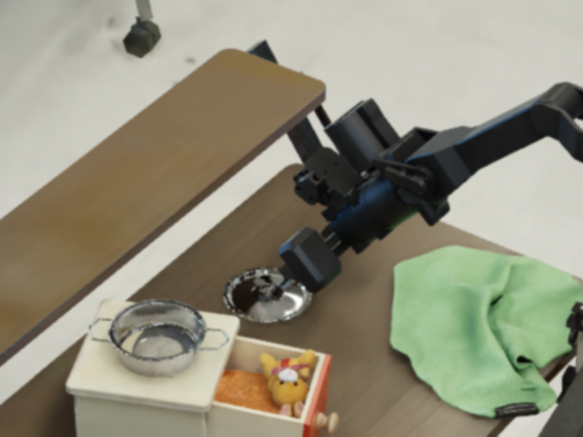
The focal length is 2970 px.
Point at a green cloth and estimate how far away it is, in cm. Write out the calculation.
Pixel: (508, 315)
Opposite edges: (391, 319), (573, 348)
Size in the image = √((573 − 391)² + (348 − 319)²) = 184 px
Physical size ≈ 20.0 cm
Distance from the camera = focal length × physical size ÷ size in the image = 2970 × 20.0 ÷ 184 = 322.8 cm
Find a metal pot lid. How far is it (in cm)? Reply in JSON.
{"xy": [262, 297], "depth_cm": 329.4}
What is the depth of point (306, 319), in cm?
327.1
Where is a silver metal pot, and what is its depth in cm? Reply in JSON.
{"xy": [176, 328], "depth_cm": 307.4}
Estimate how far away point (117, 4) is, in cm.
508.4
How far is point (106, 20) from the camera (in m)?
5.043
